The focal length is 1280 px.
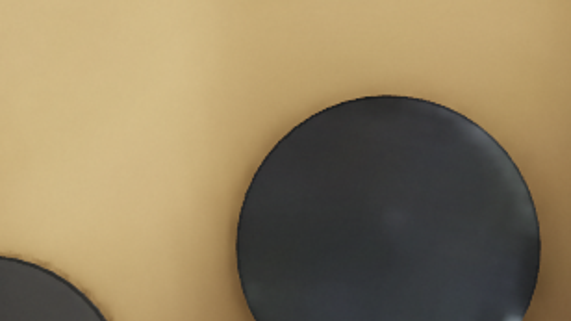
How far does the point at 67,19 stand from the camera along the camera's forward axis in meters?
0.175

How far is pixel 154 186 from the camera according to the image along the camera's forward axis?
172mm

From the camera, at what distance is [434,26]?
0.569ft

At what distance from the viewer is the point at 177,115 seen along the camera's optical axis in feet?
0.569

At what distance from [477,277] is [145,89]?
2.02 inches

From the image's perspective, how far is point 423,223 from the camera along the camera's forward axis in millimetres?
168

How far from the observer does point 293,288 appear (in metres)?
0.168

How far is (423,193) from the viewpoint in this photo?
16.9cm

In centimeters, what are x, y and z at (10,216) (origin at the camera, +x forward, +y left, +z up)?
(17.3, 3.7, -0.8)

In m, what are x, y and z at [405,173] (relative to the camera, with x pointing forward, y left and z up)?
(0.169, -0.016, -0.002)

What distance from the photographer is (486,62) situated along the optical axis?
17.3cm

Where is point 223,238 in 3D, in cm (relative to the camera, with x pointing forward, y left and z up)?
(17.1, 0.8, -1.0)

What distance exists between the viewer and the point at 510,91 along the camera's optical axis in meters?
0.172

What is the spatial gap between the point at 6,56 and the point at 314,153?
0.044 meters
